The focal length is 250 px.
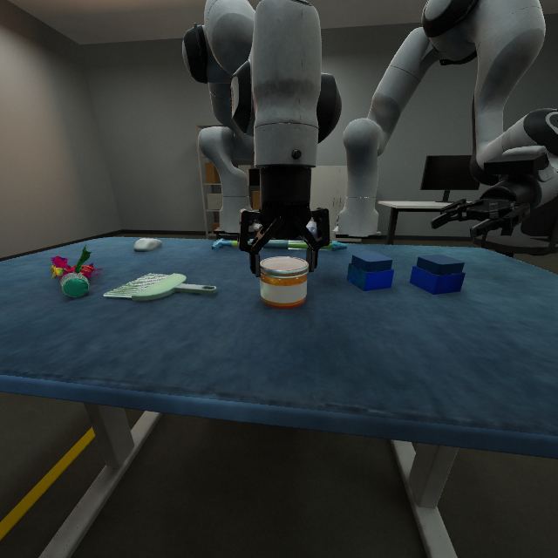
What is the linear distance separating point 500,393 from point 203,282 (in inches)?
18.45

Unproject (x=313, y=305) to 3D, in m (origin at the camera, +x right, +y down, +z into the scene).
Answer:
(0.058, 0.045, 0.411)

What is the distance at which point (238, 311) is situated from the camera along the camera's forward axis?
1.283 feet

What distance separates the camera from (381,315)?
38.1 cm

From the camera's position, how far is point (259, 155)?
1.066 ft

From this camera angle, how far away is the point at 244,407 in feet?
0.753

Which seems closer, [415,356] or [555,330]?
[415,356]

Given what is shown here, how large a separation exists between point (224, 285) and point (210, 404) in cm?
28.4

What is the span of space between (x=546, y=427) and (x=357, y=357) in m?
0.158

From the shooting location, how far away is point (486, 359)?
28.4 centimetres

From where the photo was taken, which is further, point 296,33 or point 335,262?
point 335,262

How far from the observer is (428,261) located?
1.504 feet

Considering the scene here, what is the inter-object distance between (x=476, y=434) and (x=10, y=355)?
494 millimetres

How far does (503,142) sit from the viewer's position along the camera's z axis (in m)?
0.540

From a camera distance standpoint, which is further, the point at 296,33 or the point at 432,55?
the point at 432,55

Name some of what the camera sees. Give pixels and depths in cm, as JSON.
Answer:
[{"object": "blue cube", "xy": [376, 275], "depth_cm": 46.2}, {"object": "white computer mouse", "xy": [153, 244], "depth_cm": 75.9}, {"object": "colourful feathery ornament", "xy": [70, 275], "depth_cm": 43.6}, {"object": "pale green hand brush", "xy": [146, 286], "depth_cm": 47.2}, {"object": "jar", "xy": [278, 294], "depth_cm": 38.6}]

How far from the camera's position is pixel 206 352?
0.969 ft

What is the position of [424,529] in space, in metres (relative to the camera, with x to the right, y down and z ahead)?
(0.401, 0.693, 0.678)
